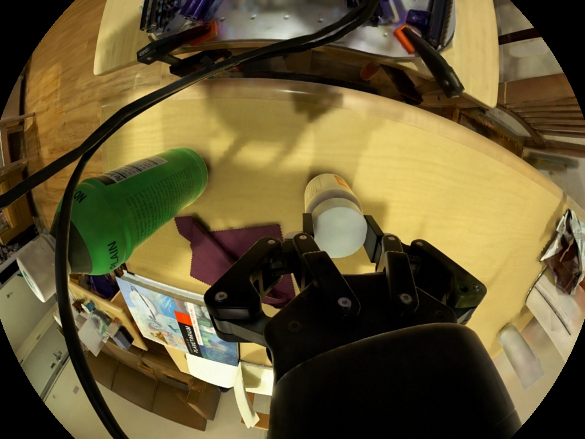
Could you estimate how far pixel (225, 157) is from the camera? Answer in cm.
around 22.4 cm
Could you estimate how far the blue book @ (175, 311) is from the camera? Answer in cm.
around 30.5 cm
Could you estimate how far pixel (211, 287) is from the camera? Answer in cm.
around 8.3 cm
Could you estimate how far pixel (335, 164) is from the camera? Answer in cm.
around 22.3 cm
Could you estimate how far pixel (466, 108) is from the camera? Answer in cm.
around 42.3 cm
Could you estimate how far pixel (341, 216) is from the camera? Answer in cm.
around 14.8 cm
Need depth of pixel (244, 93) from the camera. Answer in cm.
around 19.3 cm
Please report the distance between the lens and pixel (473, 283). Answer in cm.
around 7.8 cm
